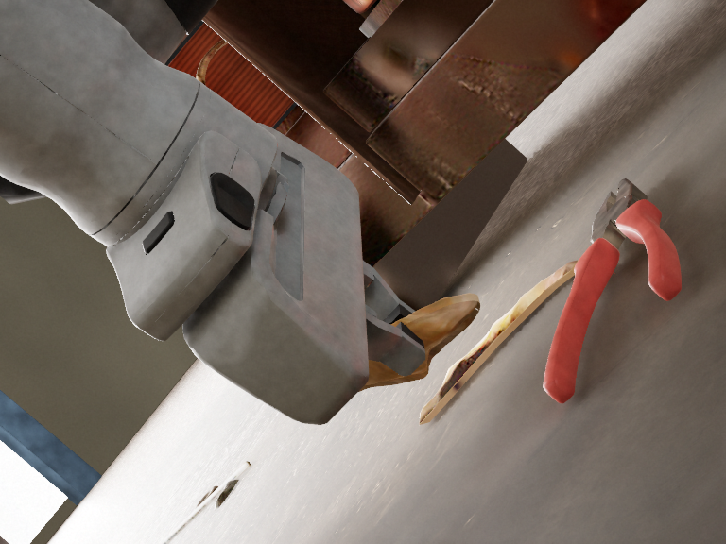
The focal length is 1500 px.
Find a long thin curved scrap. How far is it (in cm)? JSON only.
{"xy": [484, 348], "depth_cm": 81.5}
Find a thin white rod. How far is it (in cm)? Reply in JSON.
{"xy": [175, 531], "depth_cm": 142.4}
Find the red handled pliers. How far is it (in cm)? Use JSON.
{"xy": [589, 272], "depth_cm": 70.4}
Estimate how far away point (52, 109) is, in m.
0.64
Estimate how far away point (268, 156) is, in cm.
68.6
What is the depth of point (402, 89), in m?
1.00
